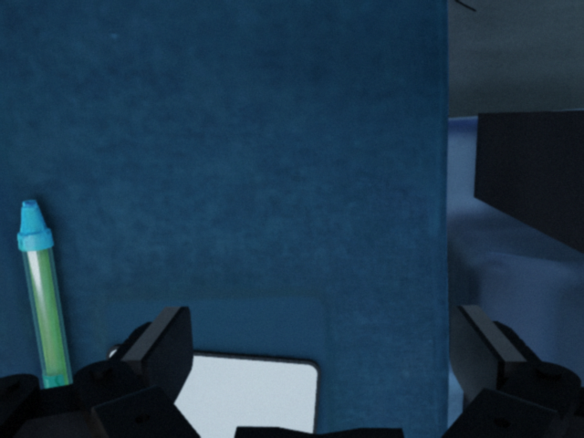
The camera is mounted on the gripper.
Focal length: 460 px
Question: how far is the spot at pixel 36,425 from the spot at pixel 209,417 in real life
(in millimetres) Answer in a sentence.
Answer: I'd say 429 millimeters.

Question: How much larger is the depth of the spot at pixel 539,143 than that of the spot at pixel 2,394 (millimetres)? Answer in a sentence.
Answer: My estimate is 455 millimeters.

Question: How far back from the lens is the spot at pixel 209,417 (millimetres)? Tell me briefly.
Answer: About 492 millimeters from the camera.

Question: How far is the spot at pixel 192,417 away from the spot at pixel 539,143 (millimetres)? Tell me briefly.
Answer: approx 504 millimeters

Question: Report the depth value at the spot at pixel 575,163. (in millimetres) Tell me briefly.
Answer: Around 476 millimeters.

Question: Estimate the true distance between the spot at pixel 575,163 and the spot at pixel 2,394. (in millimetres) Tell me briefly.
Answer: Close to 524 millimeters.

